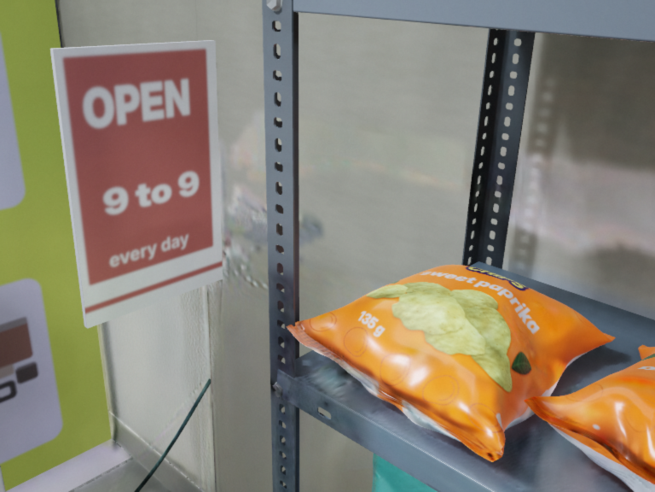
Q: In this picture, how far from the camera is the surface at column 467, row 383?
A: approximately 514 millimetres
Q: In this picture, how far from the camera is the surface at column 626, row 396?
A: approximately 475 millimetres
Q: In this picture, how far from the camera is the surface at column 449, row 429?
A: approximately 511 millimetres
Q: In this picture, how far from the camera is the surface at column 629, row 424?
A: approximately 465 millimetres
